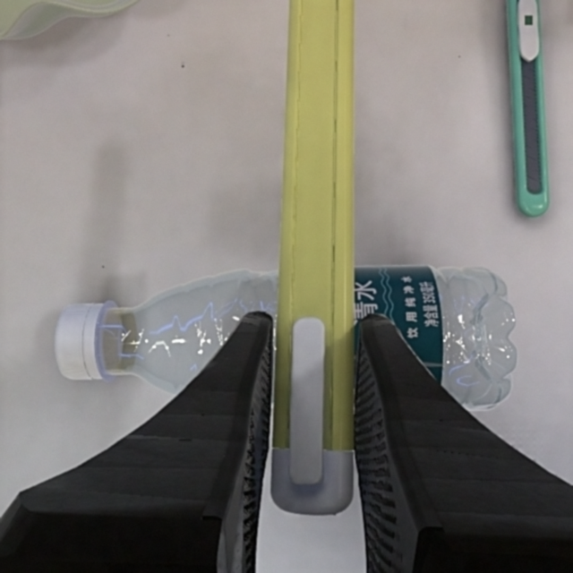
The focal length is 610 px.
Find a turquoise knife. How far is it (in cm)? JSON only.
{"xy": [523, 56], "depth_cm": 29.1}
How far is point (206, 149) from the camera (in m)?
0.299
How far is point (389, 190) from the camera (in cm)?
29.3
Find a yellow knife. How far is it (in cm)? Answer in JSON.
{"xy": [323, 128], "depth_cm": 12.5}
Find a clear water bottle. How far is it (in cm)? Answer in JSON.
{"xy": [83, 322], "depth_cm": 23.7}
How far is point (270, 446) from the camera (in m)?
0.270
